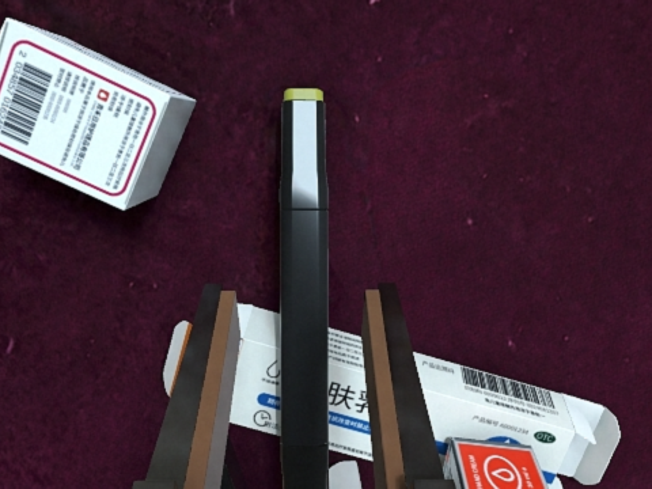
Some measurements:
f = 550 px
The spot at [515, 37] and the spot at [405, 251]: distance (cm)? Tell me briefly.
About 7.8 cm, straight-line.

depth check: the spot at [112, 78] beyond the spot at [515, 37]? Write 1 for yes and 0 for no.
0

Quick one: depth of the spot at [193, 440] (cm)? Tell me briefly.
Looks like 8.9 cm.

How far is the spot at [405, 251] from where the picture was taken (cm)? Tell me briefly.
Close to 19.0 cm.

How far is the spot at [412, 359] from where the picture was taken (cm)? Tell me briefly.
Depth: 10.3 cm.

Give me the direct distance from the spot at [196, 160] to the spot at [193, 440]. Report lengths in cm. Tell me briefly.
Just about 11.3 cm.

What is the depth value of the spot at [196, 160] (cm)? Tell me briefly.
18.2 cm, roughly.

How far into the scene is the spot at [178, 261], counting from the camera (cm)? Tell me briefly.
I'd estimate 18.9 cm.

